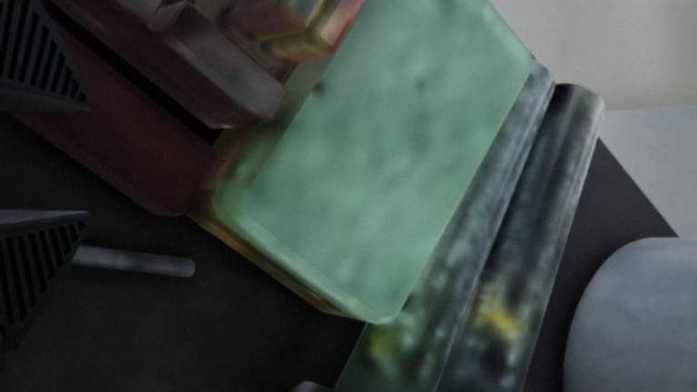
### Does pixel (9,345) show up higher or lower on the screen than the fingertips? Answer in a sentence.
Pixel (9,345) is lower in the photo.

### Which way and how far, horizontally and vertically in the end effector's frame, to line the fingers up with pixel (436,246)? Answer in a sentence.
To center pixel (436,246) on the tool axis, the gripper moves 10.2 cm right and 3.2 cm down.

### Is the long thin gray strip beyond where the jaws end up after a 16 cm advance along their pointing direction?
no

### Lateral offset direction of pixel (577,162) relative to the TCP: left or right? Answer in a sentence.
The side of the gripper that pixel (577,162) is on is the right.

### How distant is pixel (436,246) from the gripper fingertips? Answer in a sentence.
The distance separating pixel (436,246) from the fingertips is 17.3 cm.

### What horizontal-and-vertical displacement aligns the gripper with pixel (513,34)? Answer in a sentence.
Aiming the tool tip at pixel (513,34) without moving forward requires 13.4 cm right and 5.5 cm up.

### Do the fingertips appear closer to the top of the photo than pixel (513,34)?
No.

